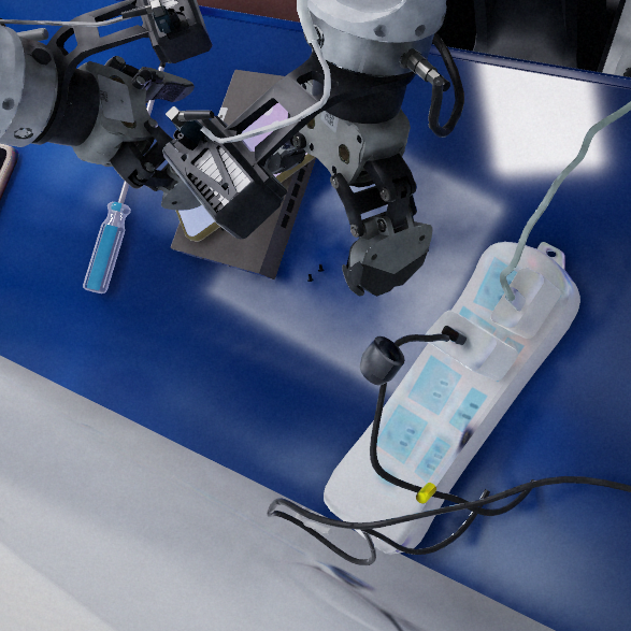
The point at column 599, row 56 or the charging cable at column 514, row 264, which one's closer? The charging cable at column 514, row 264
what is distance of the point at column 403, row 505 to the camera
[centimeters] 59.6 cm
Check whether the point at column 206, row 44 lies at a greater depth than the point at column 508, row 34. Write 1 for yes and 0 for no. 0
